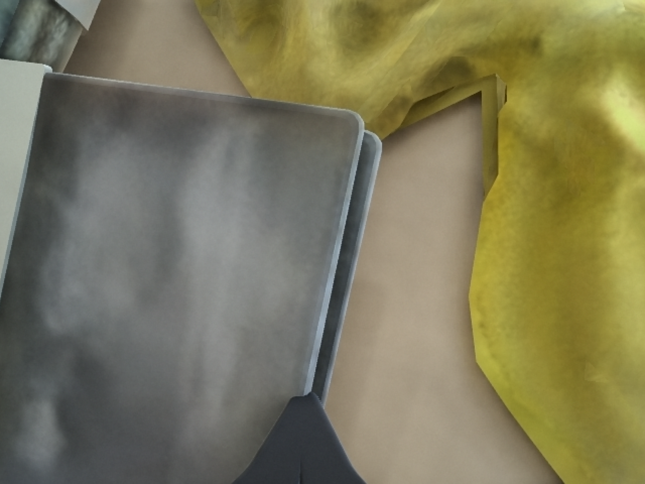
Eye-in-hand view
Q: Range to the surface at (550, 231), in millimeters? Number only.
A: 134
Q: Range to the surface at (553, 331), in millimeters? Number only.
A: 132
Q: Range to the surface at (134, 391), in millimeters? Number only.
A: 118
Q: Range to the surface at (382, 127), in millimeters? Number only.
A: 148
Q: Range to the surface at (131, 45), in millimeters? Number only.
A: 184
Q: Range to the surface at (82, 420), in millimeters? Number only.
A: 122
